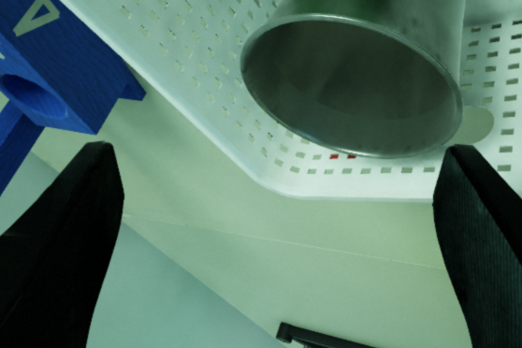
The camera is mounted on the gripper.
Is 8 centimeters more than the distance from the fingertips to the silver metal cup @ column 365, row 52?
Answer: No
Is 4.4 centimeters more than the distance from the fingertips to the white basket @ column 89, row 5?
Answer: No
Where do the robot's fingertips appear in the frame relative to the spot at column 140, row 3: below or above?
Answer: Below
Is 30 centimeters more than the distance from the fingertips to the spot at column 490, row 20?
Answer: Yes
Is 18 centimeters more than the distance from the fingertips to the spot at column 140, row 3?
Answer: Yes
